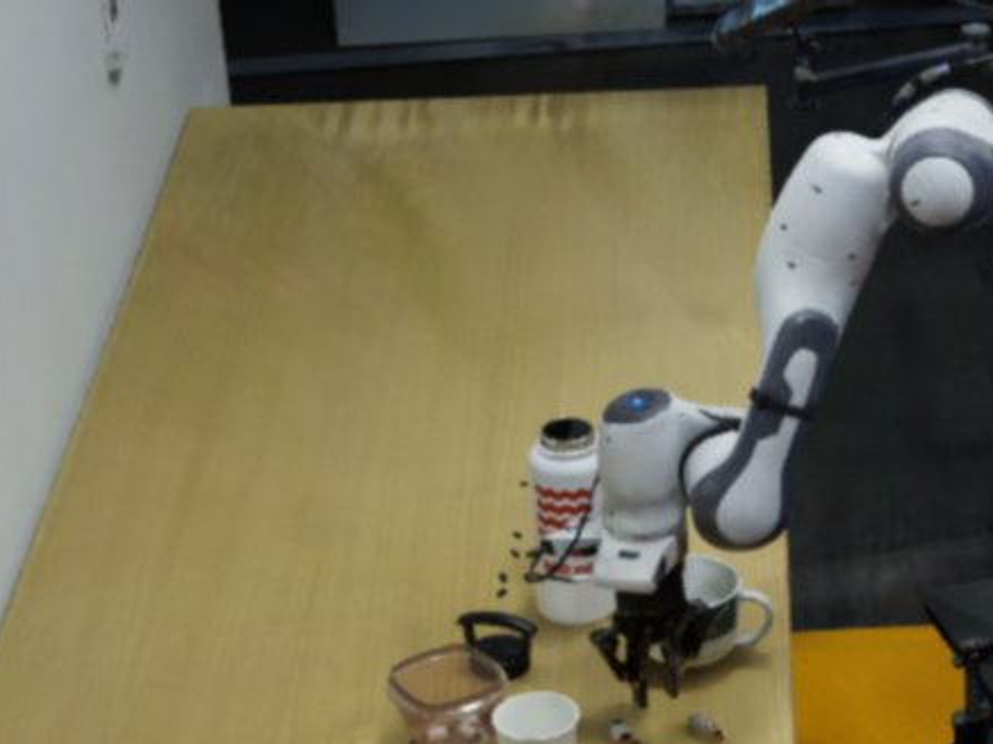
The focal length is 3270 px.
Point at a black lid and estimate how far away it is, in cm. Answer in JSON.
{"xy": [504, 647], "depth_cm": 360.6}
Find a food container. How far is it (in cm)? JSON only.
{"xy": [438, 679], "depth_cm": 351.7}
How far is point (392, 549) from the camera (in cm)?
386.6
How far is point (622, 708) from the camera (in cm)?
352.0
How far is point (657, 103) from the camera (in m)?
5.056
